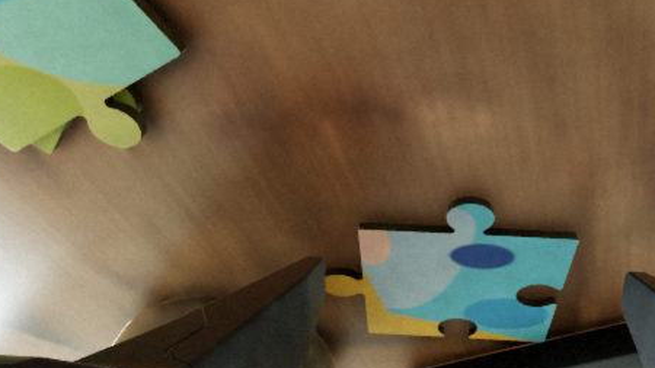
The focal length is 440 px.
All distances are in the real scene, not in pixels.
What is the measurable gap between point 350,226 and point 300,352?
3.5 centimetres

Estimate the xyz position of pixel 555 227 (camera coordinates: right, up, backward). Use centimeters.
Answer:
(6.2, -1.2, -10.7)

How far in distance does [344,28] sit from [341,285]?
0.079m

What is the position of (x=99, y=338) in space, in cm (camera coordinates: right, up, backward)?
(-7.5, -5.3, -18.8)

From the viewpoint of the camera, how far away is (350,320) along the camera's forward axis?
6.05 inches

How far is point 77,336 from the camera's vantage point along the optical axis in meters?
0.190

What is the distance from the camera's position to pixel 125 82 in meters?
0.098

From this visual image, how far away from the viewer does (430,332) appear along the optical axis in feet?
0.473

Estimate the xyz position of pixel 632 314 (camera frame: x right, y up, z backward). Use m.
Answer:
(0.072, -0.030, -0.090)

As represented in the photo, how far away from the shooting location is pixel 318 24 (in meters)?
0.085

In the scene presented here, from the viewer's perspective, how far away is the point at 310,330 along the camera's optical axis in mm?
104

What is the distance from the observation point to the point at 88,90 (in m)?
0.101

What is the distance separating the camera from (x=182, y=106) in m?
0.107

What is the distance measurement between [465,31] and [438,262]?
6.6 cm

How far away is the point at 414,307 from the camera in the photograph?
0.448ft

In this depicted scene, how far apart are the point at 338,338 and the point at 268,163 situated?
0.259 ft
